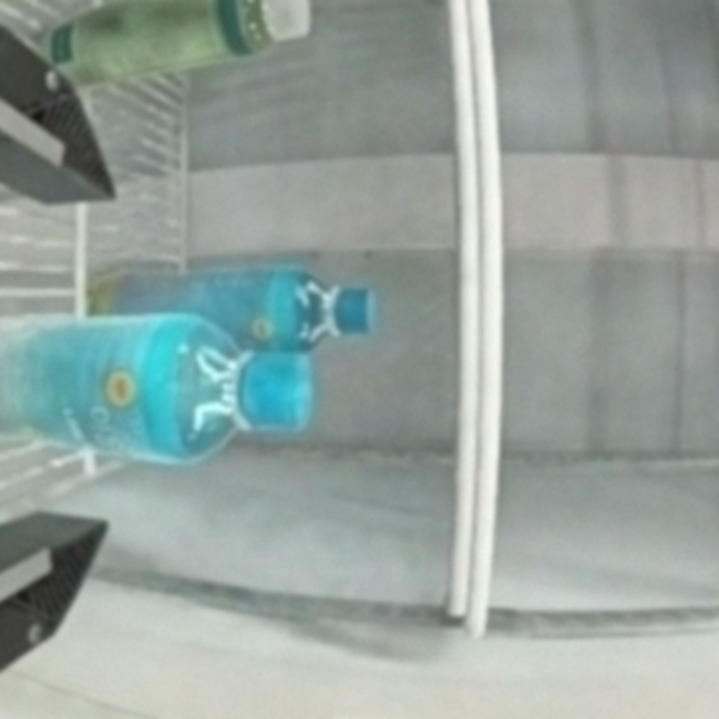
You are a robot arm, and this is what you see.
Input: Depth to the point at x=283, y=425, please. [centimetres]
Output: 23.0
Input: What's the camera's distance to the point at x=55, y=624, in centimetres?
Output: 13.1
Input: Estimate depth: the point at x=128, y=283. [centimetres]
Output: 40.2
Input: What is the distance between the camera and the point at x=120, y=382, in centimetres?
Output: 21.9
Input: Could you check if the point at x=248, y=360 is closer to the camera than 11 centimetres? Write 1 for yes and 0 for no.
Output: 0
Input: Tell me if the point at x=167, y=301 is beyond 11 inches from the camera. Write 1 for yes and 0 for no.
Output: 1
